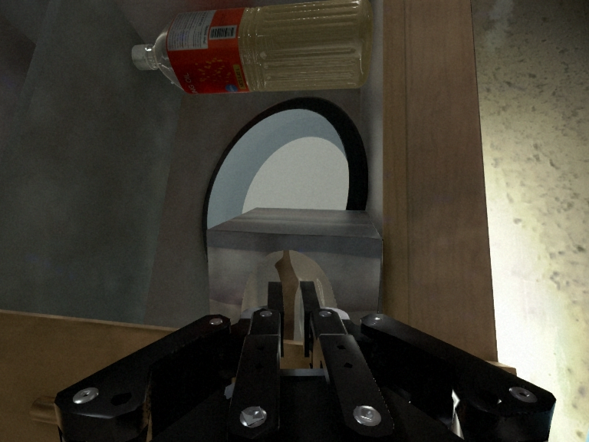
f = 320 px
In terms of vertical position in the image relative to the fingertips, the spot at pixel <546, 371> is further down.
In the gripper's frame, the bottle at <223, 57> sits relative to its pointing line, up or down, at 0.196 m up.
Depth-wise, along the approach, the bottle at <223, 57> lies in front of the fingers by 0.234 m.
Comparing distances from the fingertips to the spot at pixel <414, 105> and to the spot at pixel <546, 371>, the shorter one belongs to the spot at pixel <414, 105>.
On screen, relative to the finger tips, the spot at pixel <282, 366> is lower.
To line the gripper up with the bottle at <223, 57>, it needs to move 0.070 m to the left.
